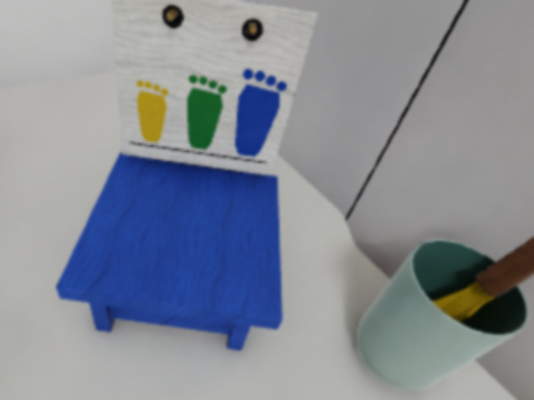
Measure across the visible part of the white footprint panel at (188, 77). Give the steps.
True span ≈ 12.9 cm
Opposite edges: (116, 65), (293, 96)
Span in pixels = √((293 − 116)² + (96 − 65)²) = 180 px
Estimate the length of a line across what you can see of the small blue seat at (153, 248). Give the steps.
True span ≈ 15.0 cm
Opposite edges: (79, 237), (280, 267)
Span in pixels = √((280 − 79)² + (267 − 237)²) = 203 px
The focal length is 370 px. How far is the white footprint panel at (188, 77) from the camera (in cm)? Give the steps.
Distance from the camera = focal length × true span / span in pixels = 370 × 12.9 / 180 = 26.5 cm
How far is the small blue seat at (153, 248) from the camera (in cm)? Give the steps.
Distance from the camera = focal length × true span / span in pixels = 370 × 15.0 / 203 = 27.3 cm
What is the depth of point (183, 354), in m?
0.284
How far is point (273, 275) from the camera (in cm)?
26.7
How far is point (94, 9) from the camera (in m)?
0.520
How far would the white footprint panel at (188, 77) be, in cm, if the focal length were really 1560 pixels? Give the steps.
Distance from the camera = focal length × true span / span in pixels = 1560 × 12.9 / 180 = 111.8 cm
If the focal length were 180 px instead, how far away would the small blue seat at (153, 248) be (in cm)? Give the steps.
Distance from the camera = focal length × true span / span in pixels = 180 × 15.0 / 203 = 13.3 cm
